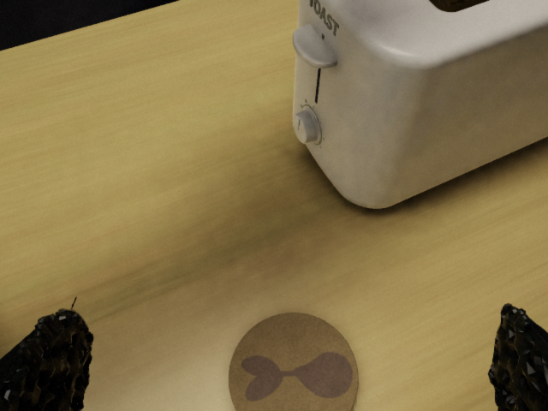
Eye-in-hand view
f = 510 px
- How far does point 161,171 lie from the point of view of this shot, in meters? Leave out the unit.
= 0.457
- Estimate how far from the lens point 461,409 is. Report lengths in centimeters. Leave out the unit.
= 34.2
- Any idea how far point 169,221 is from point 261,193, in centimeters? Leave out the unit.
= 8.1
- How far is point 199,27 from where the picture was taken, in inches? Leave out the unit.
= 22.1
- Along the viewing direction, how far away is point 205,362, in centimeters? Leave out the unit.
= 36.5
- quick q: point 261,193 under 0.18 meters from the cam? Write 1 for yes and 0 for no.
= 0
